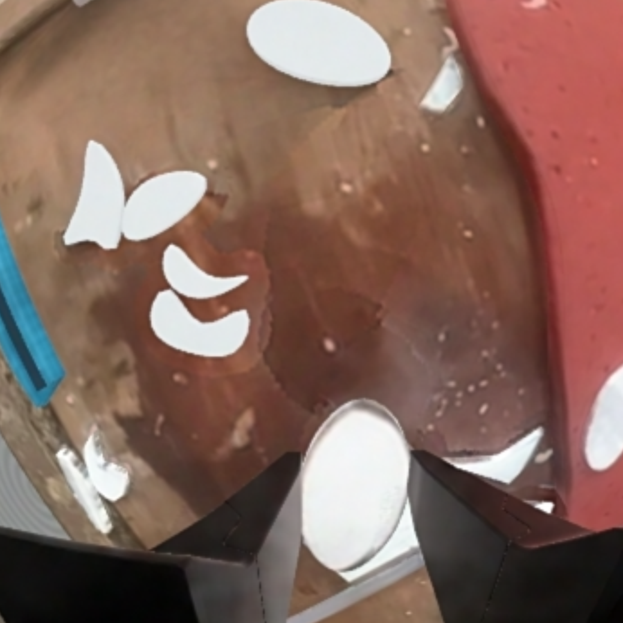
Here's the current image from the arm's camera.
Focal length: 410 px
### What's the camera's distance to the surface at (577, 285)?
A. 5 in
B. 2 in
A

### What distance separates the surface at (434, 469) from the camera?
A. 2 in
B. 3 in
B

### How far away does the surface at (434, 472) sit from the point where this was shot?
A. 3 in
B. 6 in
A

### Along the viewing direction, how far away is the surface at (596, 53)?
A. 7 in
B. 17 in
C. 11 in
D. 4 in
D

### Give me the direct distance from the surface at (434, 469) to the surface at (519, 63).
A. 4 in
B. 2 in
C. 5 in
C

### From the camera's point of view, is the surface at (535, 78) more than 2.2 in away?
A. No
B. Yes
B

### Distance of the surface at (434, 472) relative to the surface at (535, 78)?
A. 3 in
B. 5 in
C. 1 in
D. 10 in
B

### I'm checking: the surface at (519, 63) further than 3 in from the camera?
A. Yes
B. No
A

